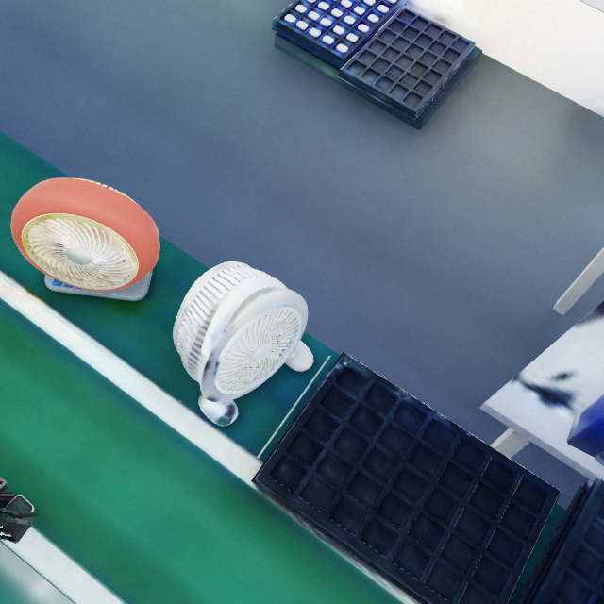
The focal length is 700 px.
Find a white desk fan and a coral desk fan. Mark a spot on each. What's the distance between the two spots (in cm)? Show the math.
White desk fan: pixel (248, 331), depth ≈ 110.2 cm
Coral desk fan: pixel (46, 227), depth ≈ 116.7 cm
Difference across the image ≈ 37.9 cm
Depth difference = 116.7 - 110.2 = 6.5 cm
Distance = √(difference across the image² + depth difference²) = √(37.9² + 6.5²) = 38.5 cm
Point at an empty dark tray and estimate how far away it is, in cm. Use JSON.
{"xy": [408, 100], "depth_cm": 254.0}
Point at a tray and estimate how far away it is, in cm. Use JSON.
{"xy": [537, 582], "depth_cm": 112.5}
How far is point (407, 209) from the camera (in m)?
2.429
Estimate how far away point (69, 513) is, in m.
1.152
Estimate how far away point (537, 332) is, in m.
2.242
